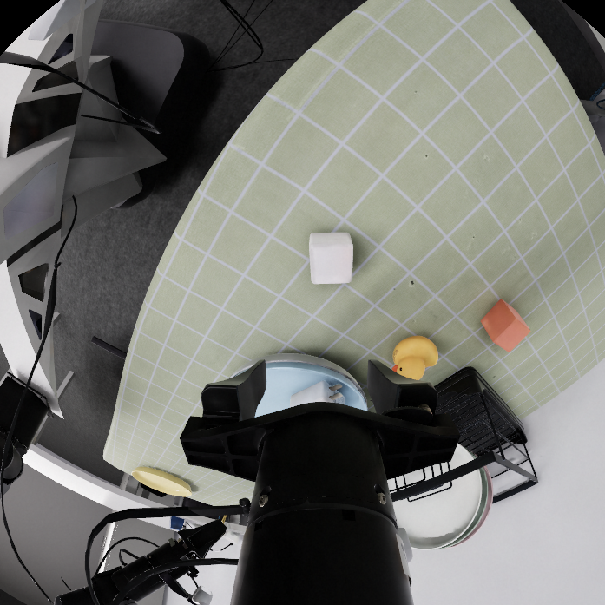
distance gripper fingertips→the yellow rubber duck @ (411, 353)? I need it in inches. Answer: I estimate 4.7 inches.
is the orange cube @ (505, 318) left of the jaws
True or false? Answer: False.
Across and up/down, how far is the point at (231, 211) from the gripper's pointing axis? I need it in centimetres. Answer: Go 7.0 centimetres left and 12.3 centimetres up.
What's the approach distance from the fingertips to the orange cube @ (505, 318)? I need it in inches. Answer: 1.6 inches from the fingertips.
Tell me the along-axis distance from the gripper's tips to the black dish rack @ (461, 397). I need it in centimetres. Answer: 10.2 centimetres ahead.
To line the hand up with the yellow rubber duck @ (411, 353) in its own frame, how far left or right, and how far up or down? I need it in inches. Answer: You'd move 3.9 inches right and 0.6 inches down.
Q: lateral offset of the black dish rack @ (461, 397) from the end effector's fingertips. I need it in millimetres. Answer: Roughly 201 millimetres right.
